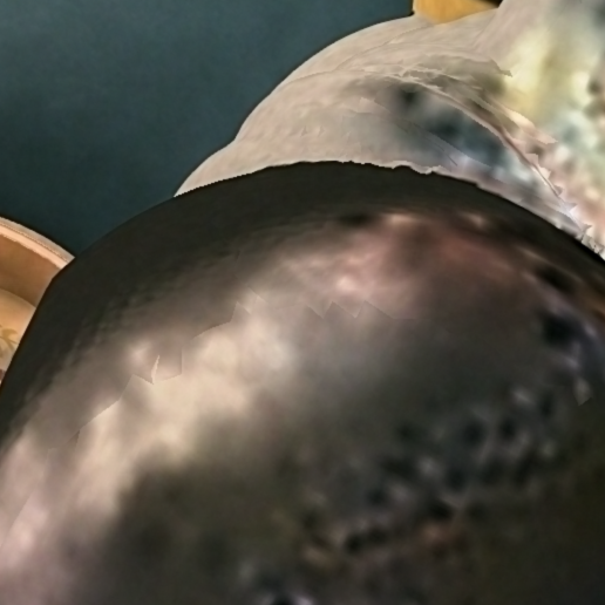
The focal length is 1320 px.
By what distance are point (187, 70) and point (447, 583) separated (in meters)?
0.22

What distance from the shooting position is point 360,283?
0.383 ft

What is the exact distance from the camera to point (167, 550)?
0.369ft

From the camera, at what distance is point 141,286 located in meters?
0.12

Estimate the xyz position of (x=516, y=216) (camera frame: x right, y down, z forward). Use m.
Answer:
(0.021, -0.009, 0.130)

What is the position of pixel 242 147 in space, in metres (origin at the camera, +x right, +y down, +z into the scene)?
(-0.007, -0.018, 0.155)

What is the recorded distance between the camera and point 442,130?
0.14 meters

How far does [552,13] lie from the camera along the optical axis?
151 millimetres

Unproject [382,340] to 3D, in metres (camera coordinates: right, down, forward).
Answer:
(0.007, 0.003, 0.114)

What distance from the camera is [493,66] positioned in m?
0.15

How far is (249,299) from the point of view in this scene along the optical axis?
117 mm

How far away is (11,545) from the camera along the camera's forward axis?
119mm

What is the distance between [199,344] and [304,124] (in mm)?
43

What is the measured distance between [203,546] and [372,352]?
0.02 m

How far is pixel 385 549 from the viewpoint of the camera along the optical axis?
4.33 inches

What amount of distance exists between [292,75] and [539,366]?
10.1 cm

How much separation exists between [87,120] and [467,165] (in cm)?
18.7
